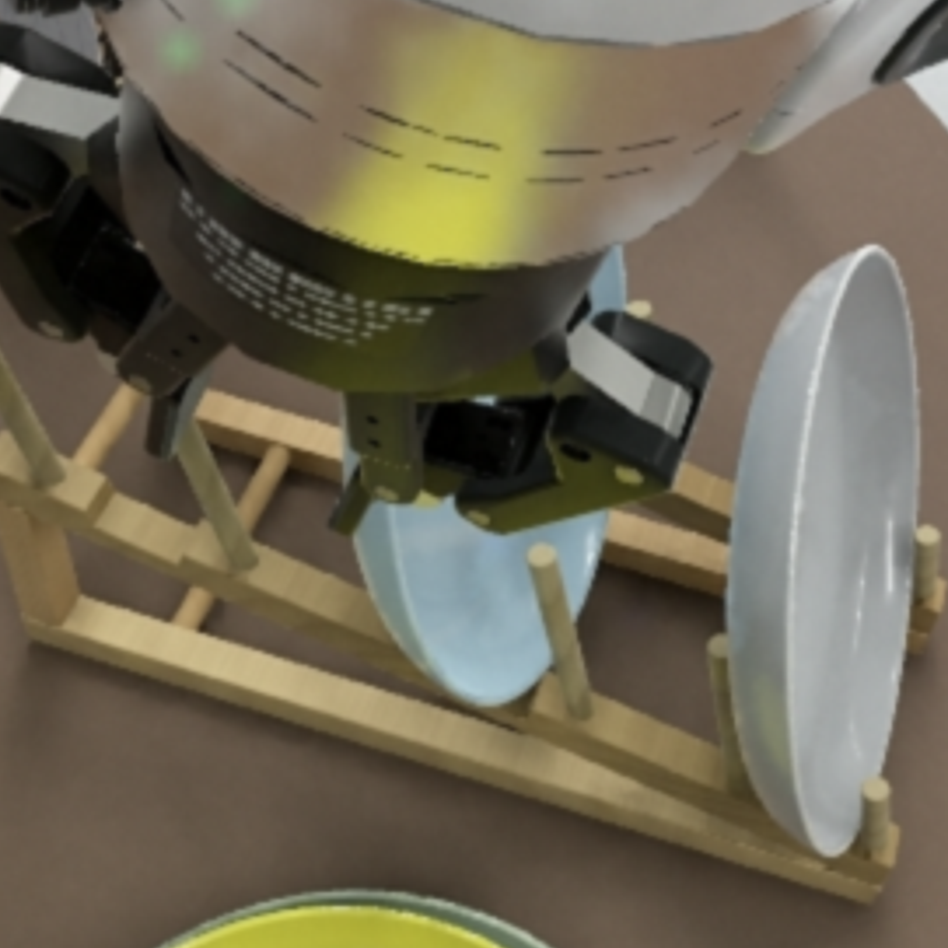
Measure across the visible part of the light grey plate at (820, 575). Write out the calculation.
Physical size ≈ 15.8 cm
Opposite edges: (804, 842), (838, 259)
Apparent size = √((838 - 804)² + (842 - 259)²) = 584 px
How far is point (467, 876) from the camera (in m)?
0.52
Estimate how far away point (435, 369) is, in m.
0.23
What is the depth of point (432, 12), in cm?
14.1
